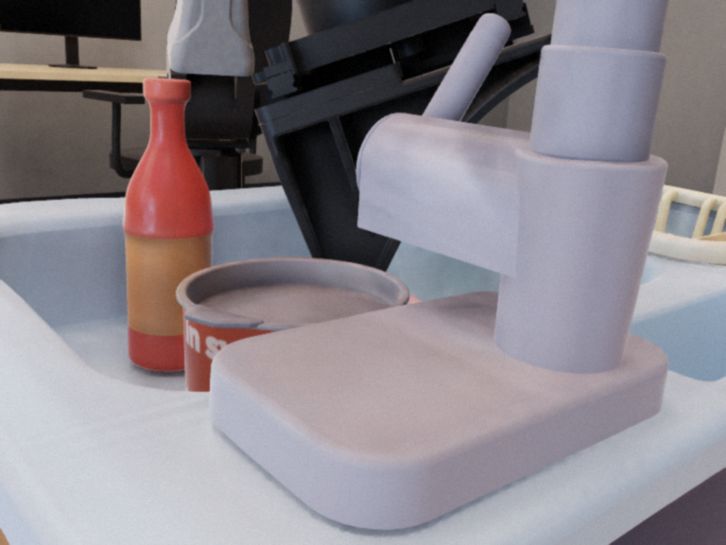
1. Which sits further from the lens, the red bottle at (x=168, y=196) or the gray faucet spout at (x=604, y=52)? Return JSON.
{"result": "red bottle"}
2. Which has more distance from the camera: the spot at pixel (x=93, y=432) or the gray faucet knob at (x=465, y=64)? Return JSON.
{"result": "gray faucet knob at (x=465, y=64)"}
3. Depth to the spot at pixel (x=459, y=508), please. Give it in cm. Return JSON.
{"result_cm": 11.3}
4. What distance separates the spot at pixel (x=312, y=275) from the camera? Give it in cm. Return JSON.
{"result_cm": 24.0}
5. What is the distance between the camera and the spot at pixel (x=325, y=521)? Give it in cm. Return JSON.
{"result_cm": 10.8}
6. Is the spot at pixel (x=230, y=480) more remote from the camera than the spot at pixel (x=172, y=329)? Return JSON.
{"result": false}
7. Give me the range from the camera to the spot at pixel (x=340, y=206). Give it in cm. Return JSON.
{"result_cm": 26.7}
